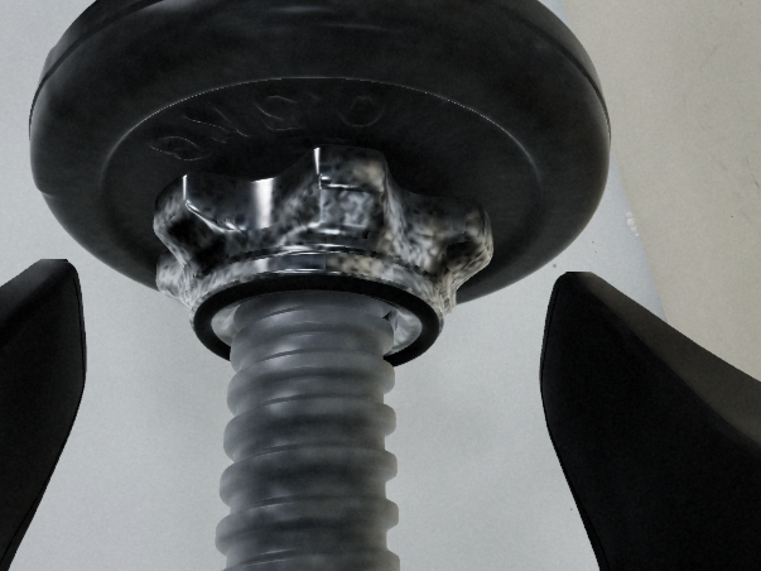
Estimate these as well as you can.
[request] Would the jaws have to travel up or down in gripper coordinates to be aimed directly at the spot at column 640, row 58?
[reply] down
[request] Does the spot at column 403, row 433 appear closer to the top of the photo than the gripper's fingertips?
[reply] no
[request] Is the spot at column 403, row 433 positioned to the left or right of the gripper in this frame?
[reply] right
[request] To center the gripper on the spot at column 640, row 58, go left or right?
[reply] right
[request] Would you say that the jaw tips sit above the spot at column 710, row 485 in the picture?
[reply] yes
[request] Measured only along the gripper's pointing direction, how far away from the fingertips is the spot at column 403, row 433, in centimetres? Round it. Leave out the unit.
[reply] 33
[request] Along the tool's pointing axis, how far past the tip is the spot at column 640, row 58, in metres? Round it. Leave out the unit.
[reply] 0.38
